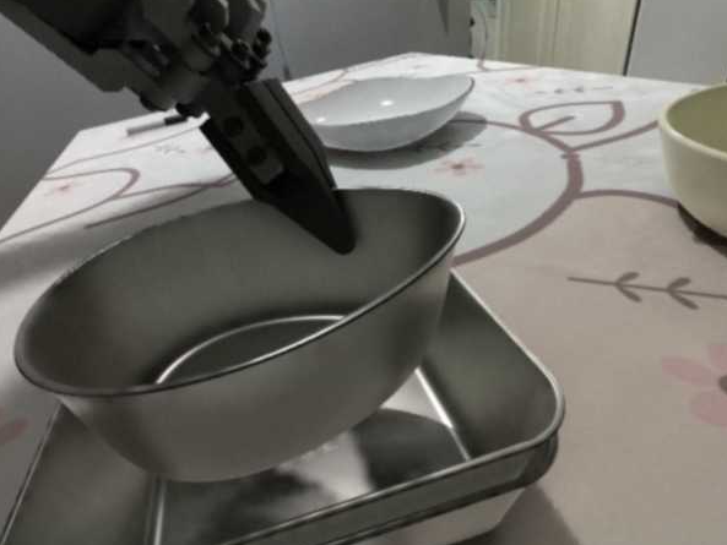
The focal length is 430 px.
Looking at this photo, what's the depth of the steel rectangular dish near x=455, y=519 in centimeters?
10.9 centimeters
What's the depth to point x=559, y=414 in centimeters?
9.9 centimeters
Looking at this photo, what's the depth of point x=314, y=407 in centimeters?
9.6 centimeters
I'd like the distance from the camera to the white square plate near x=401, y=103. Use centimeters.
52.6 centimeters
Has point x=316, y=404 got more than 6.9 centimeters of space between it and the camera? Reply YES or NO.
YES
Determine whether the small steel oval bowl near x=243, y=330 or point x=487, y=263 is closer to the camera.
The small steel oval bowl near x=243, y=330
